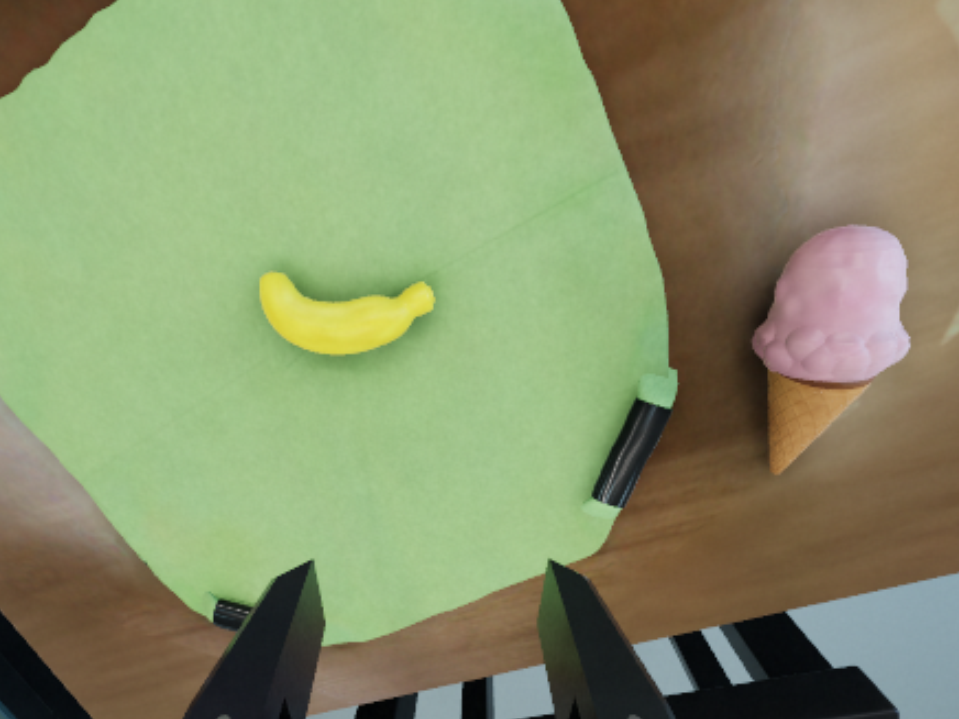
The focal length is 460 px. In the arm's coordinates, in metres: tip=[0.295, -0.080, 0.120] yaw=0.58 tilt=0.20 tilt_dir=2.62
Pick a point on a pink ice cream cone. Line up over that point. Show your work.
Pink ice cream cone: at (850, 289)
Going straight down, the gripper lands at: (454, 435)
Gap right in the picture ≈ 0.129 m
Gap up in the picture ≈ 0.070 m
Picture right, in the arm's axes = (cos(yaw), sin(yaw)) = (cos(0.58), sin(0.58)) = (0.836, 0.548)
Picture up, in the arm's axes = (-sin(yaw), cos(yaw)) = (-0.548, 0.836)
Move = gap right × picture right + gap up × picture up = 0.129 × (0.836, 0.548) + 0.070 × (-0.548, 0.836) = (0.069, 0.129) m
Target = tip + move = (0.295, -0.080) + (0.069, 0.129) = (0.364, 0.049) m
Length of the move = √(0.069² + 0.129²) = 0.146 m
Lined up already (within 0.02 m)? 0.146 ≥ 0.02, so no
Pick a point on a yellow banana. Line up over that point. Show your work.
Yellow banana: at (295, 315)
Going straight down, the gripper lands at: (454, 435)
Gap right in the picture ≈ -0.063 m
Gap up in the picture ≈ 0.057 m
Picture right, in the arm's axes = (cos(yaw), sin(yaw)) = (cos(0.58), sin(0.58)) = (0.836, 0.548)
Picture up, in the arm's axes = (-sin(yaw), cos(yaw)) = (-0.548, 0.836)
Move = gap right × picture right + gap up × picture up = -0.063 × (0.836, 0.548) + 0.057 × (-0.548, 0.836) = (-0.084, 0.013) m
Target = tip + move = (0.295, -0.080) + (-0.084, 0.013) = (0.211, -0.067) m
Length of the move = √((-0.084)² + 0.013²) = 0.085 m
Lined up already (within 0.02 m)? 0.085 ≥ 0.02, so no
